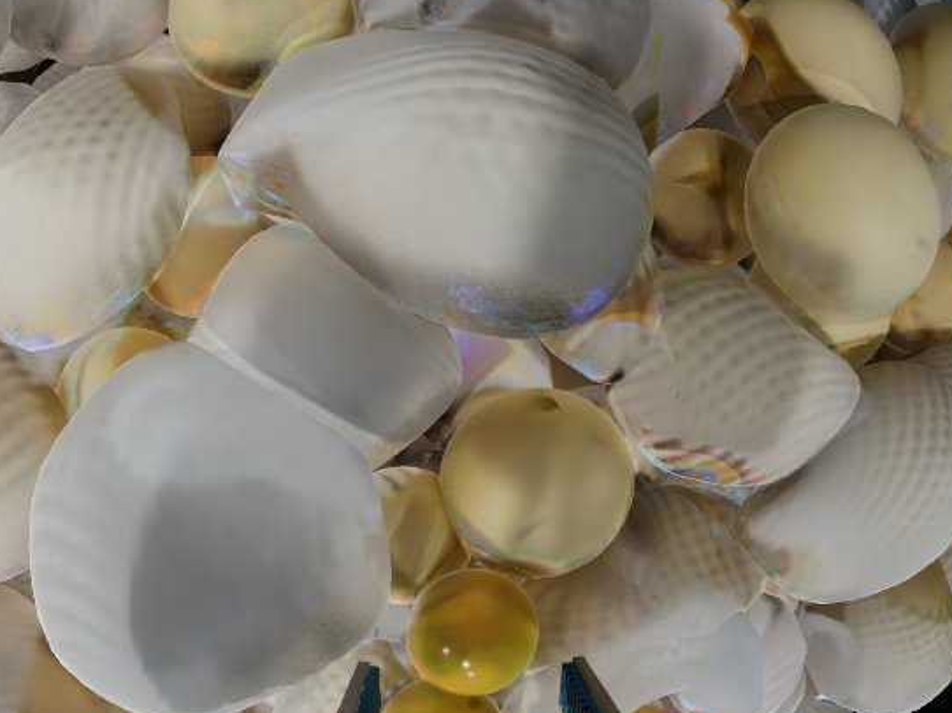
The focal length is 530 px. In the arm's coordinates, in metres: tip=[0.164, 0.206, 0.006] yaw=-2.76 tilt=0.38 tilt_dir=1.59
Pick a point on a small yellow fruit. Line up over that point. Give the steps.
Small yellow fruit: at (457, 631)
Where the gripper would land: (476, 653)
Error right in the picture ~ -0.008 m
Error up in the picture ~ 0.005 m
Picture right, in the arm's axes = (cos(yaw), sin(yaw)) = (cos(-2.76), sin(-2.76)) = (-0.928, -0.372)
Picture up, in the arm's axes = (-sin(yaw), cos(yaw)) = (0.372, -0.928)
Move = error right * picture right + error up * picture up = -0.008 * (-0.928, -0.372) + 0.005 * (0.372, -0.928) = (0.009, -0.002) m
Target = tip + move = (0.164, 0.206) + (0.009, -0.002) = (0.173, 0.204) m
Distance to move = sqrt(0.009**2 + (-0.002)**2) = 0.009 m
Already lined up (within 0.02 m)? 0.009 < 0.02, so yes
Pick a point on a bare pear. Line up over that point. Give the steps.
Bare pear: at (504, 499)
Where the gripper would land: (476, 653)
Error right in the picture ~ 0.005 m
Error up in the picture ~ 0.041 m
Picture right, in the arm's axes = (cos(yaw), sin(yaw)) = (cos(-2.76), sin(-2.76)) = (-0.928, -0.372)
Picture up, in the arm's axes = (-sin(yaw), cos(yaw)) = (0.372, -0.928)
Move = error right * picture right + error up * picture up = 0.005 * (-0.928, -0.372) + 0.041 * (0.372, -0.928) = (0.011, -0.040) m
Target = tip + move = (0.164, 0.206) + (0.011, -0.040) = (0.175, 0.166) m
Distance to move = sqrt(0.011**2 + (-0.040)**2) = 0.041 m
Already lined up (within 0.02 m)? 0.041 >= 0.02, so no
